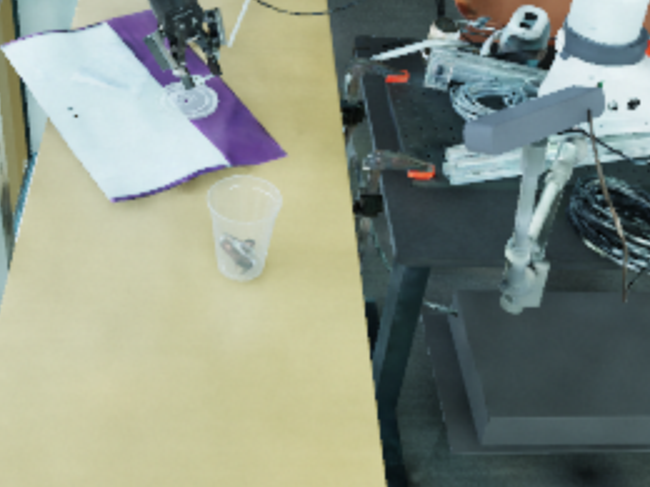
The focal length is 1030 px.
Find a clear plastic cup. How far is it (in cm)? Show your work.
Position in the image: (246, 203)
Endpoints: (245, 174), (245, 279)
Size in the image = 279 - 174 = 105 px
Physical size ≈ 13.7 cm
Depth = focal length · physical size / size in the image = 1030 · 13.7 / 105 = 134.4 cm
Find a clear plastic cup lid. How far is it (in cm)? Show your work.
Position in the image: (188, 111)
Endpoints: (155, 101), (217, 101)
Size in the image = 217 - 155 = 62 px
Physical size ≈ 9.9 cm
Depth = focal length · physical size / size in the image = 1030 · 9.9 / 62 = 164.5 cm
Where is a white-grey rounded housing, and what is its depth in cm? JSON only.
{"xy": [531, 33], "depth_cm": 179.5}
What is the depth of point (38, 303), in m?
1.29
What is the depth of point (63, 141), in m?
1.55
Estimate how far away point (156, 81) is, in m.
1.69
